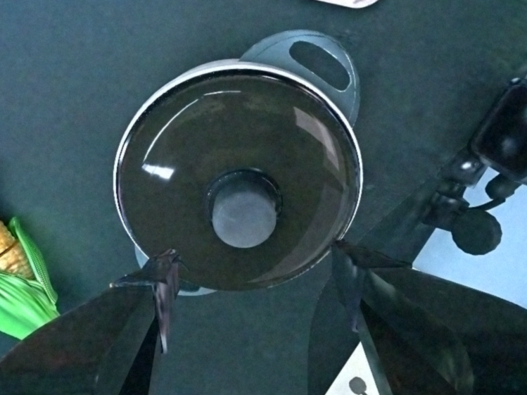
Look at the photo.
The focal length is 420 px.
**Question:** how much do i slide the jaws over and up or down so they're lined up on the toy corn leaf located at (41, 275)
(A) left by 12.3cm, down by 7.5cm
(B) right by 12.3cm, down by 7.5cm
(C) left by 12.3cm, up by 7.5cm
(D) right by 12.3cm, up by 7.5cm
**Answer:** (A)

**Question:** If I'm looking through this camera, how far away is the toy corn leaf located at (41, 275)?
(A) 25.7cm
(B) 48.9cm
**Answer:** (A)

**Question:** Does the dark pot lid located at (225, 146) lie closer than 13cm to the tips of the claw?
(A) No
(B) Yes
**Answer:** (B)

**Question:** The white pot located at (348, 101) sideways from the fingers: how far?
(A) right by 4.5cm
(B) left by 4.5cm
**Answer:** (A)

**Question:** how far do I still have to push forward to be even with the spot at (431, 191)
(A) 11.8cm
(B) 19.7cm
**Answer:** (A)

**Question:** Relative to the gripper, how far over to the left or right is the spot at (331, 224)?
(A) right by 3.8cm
(B) left by 3.8cm
**Answer:** (A)

